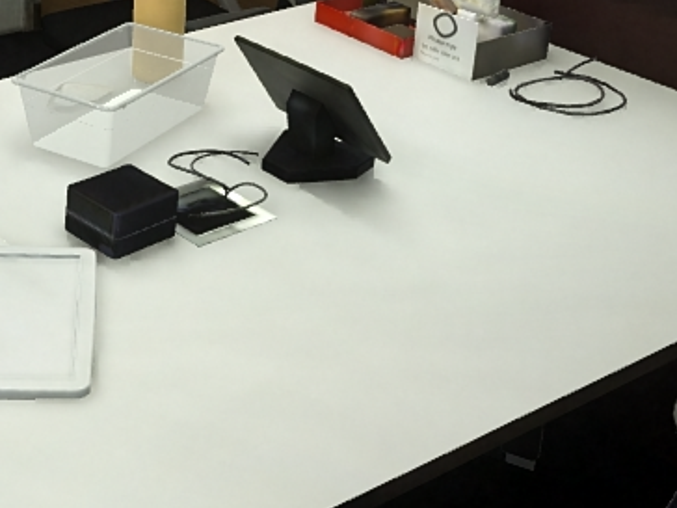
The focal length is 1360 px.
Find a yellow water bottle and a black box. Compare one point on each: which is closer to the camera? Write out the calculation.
Yellow water bottle: at (151, 6), depth ≈ 235.5 cm
Black box: at (146, 209), depth ≈ 184.5 cm
Compare the depths: 184.5 < 235.5
Answer: black box
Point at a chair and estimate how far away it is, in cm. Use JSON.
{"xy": [192, 23], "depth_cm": 311.2}
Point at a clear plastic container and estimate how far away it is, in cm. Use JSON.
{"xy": [118, 118], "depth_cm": 206.4}
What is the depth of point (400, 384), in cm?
160.1
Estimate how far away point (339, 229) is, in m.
1.944
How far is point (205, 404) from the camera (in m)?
1.553
